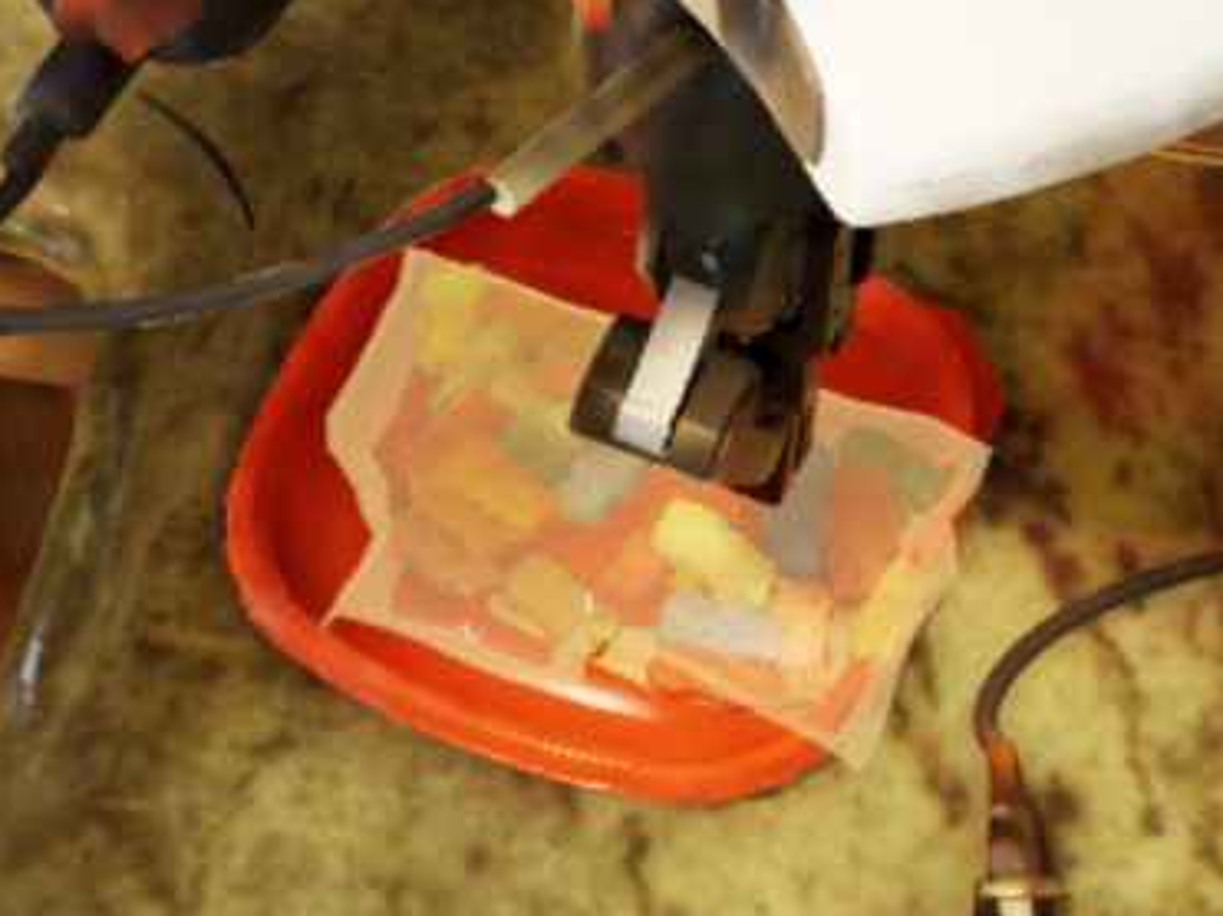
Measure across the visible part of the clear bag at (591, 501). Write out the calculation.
Real size ≈ 14.3 cm
Endpoints: (326, 428), (938, 598)
Apparent size = √((938 − 326)² + (598 − 428)²) = 635 px
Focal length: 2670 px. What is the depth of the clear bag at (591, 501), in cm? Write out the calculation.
Depth = focal length × real size ÷ apparent size = 2670 × 14.3 ÷ 635 = 60.1 cm
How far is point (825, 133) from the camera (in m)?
0.36
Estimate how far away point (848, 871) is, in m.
0.58
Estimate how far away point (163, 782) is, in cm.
57.6
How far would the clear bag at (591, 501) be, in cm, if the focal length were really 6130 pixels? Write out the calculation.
Depth = focal length × real size ÷ apparent size = 6130 × 14.3 ÷ 635 = 138.0 cm
